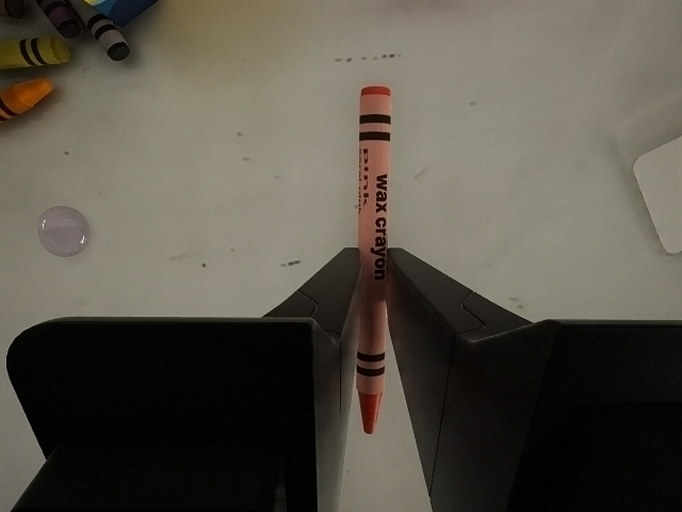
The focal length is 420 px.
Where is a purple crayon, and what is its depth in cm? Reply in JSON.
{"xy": [58, 19], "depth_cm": 14.3}
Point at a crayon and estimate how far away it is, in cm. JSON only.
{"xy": [373, 230], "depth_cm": 10.5}
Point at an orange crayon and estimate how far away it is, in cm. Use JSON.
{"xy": [9, 105], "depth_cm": 14.8}
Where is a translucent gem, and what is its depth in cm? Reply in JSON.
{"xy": [60, 239], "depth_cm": 15.4}
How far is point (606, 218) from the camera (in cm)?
16.2
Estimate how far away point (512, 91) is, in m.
0.154
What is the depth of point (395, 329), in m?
0.096
